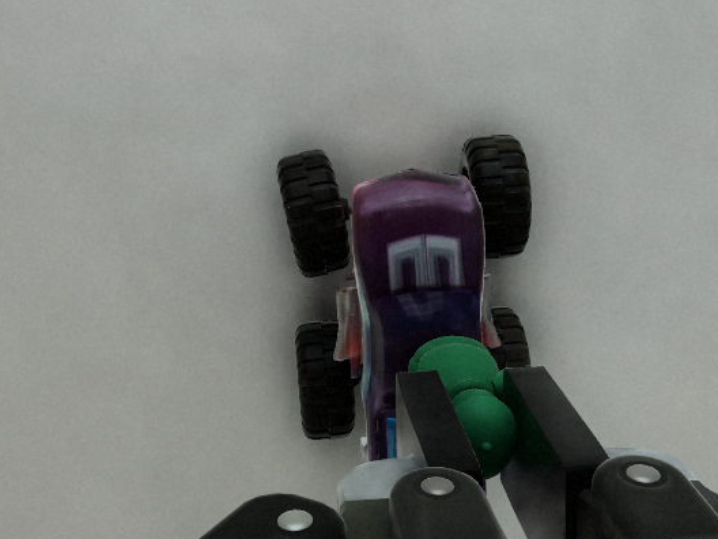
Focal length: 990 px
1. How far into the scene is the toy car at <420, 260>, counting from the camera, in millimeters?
192 millimeters
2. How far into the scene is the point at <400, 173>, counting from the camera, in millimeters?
198 millimeters
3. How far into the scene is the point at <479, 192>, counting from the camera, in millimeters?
208 millimeters
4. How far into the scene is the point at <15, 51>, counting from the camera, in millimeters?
215 millimeters
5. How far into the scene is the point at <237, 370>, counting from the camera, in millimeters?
242 millimeters
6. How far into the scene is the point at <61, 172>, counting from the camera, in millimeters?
224 millimeters
